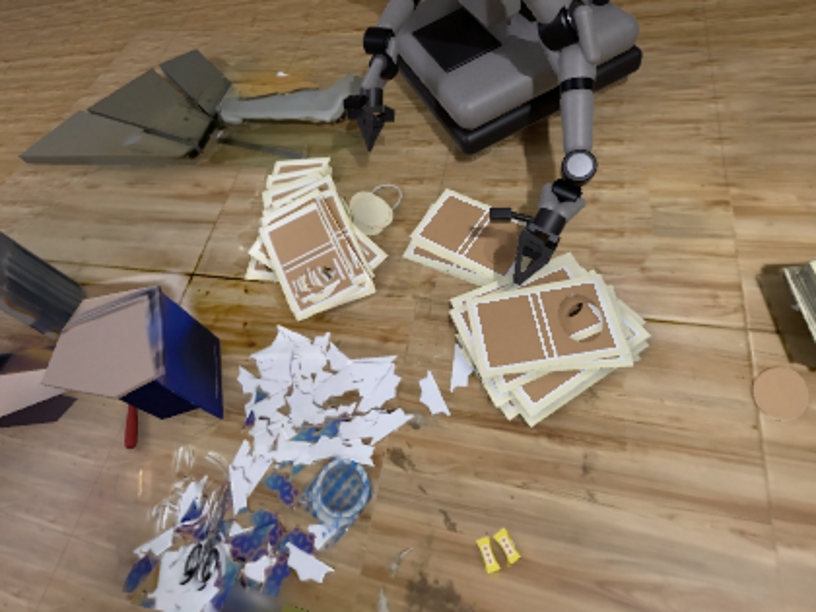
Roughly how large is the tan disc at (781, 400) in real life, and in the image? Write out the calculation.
Real span ≈ 9.3 cm
Edges: (781, 365), (781, 421)
Span in pixels = 421 - 365 = 56 px
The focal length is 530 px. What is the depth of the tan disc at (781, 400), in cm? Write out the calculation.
Depth = focal length · real span / span in pixels = 530 · 9.3 / 56 = 88.0 cm
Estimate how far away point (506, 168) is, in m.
1.291
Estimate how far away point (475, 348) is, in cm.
101.5
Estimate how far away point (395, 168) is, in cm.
139.1
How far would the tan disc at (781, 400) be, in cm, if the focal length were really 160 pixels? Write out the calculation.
Depth = focal length · real span / span in pixels = 160 · 9.3 / 56 = 26.6 cm
